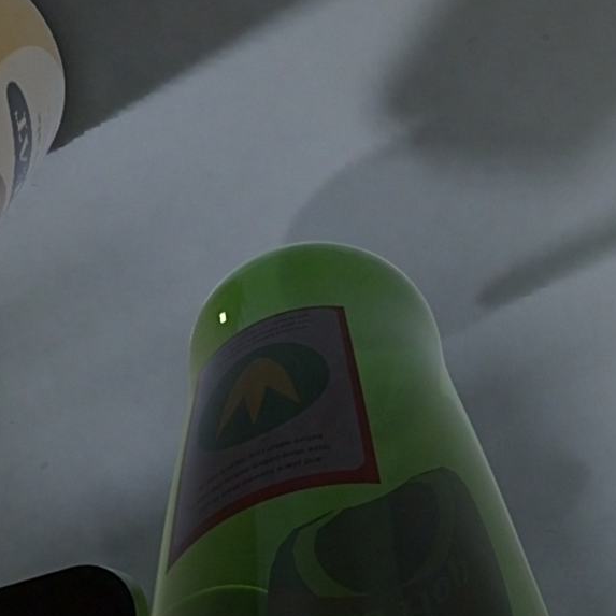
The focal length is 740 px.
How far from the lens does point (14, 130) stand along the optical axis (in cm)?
13.9

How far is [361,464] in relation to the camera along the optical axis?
123 millimetres

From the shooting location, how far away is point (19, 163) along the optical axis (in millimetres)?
145

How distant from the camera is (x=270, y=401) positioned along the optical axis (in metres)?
0.141

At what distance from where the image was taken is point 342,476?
120 millimetres

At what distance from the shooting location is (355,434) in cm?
12.9

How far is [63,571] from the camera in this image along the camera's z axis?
0.359 ft
